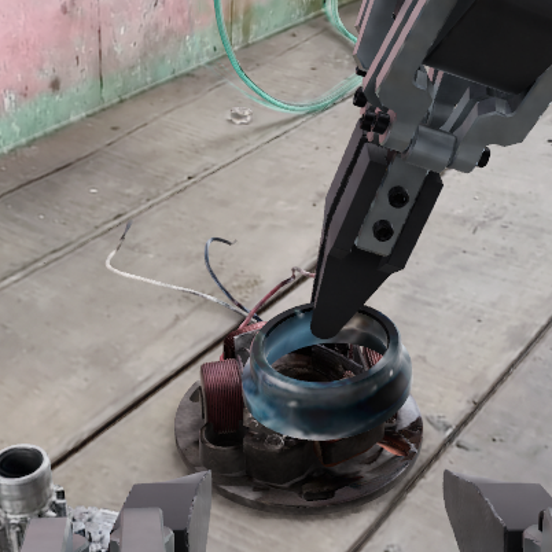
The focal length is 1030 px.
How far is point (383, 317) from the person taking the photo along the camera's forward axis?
28.7 centimetres

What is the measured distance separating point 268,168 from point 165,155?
0.082m

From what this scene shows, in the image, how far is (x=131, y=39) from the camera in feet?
2.876

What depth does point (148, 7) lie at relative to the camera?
0.881 m

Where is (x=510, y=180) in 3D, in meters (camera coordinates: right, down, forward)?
(0.171, -0.070, 0.756)

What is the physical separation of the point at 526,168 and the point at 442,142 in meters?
0.555

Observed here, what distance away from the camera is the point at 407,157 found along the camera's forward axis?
244mm

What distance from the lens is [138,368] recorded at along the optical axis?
551mm

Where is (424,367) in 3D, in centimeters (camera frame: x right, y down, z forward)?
(7.9, 4.8, 55.2)

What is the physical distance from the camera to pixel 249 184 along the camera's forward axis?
755 mm

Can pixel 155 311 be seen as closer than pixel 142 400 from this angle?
No

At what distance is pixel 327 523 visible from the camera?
0.450 meters

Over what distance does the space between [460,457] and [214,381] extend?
121 mm

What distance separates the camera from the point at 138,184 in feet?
2.463

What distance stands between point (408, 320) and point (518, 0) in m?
0.396
